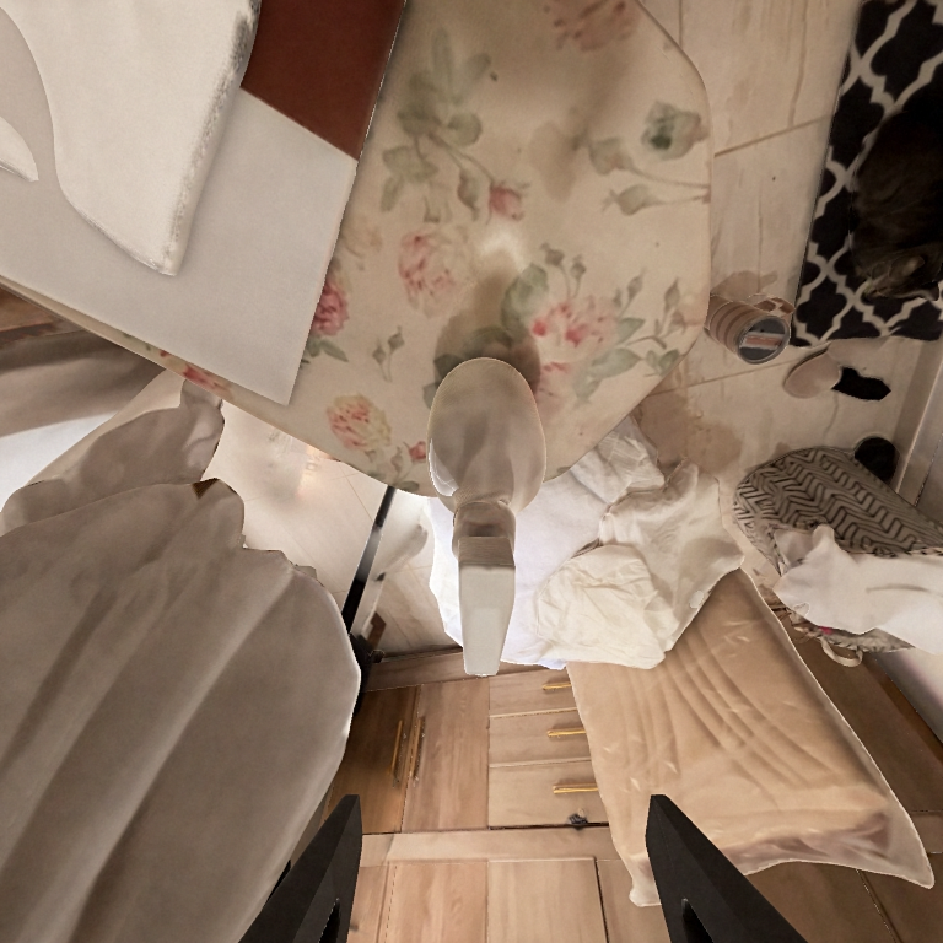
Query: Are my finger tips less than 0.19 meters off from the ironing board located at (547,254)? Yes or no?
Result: No.
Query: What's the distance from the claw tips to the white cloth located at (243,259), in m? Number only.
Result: 0.340
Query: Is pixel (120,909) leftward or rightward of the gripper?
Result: left
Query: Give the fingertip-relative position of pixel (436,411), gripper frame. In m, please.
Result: left 0.029, up 0.066, forward 0.194
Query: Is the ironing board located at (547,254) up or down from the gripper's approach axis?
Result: up
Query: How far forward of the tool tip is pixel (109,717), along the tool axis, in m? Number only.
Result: 0.127
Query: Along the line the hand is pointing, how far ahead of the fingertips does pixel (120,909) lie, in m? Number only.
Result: 0.081
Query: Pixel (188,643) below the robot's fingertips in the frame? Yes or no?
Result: No.
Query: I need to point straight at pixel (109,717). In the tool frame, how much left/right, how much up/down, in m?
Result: left 0.217, down 0.103
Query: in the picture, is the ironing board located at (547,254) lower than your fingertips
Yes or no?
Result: No.
